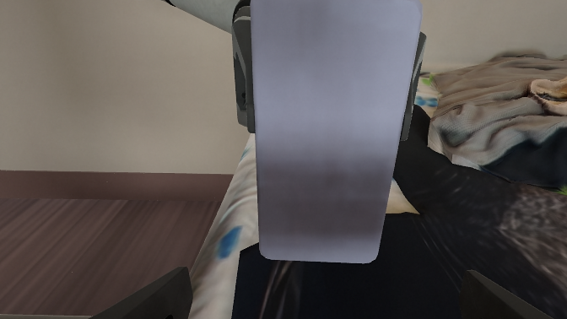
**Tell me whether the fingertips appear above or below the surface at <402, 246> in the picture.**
below

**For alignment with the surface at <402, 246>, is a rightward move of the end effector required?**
yes

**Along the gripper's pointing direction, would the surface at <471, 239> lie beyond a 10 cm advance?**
yes

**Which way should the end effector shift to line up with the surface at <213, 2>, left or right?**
left

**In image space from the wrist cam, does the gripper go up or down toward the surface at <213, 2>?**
up

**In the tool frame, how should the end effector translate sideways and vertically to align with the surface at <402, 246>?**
7.2 cm to the right; 12.7 cm down

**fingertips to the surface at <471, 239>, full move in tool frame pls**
14.3 cm to the right; 12.9 cm down; 20.0 cm forward

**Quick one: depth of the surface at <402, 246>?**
33.8 cm

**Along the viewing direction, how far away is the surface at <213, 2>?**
38.5 cm

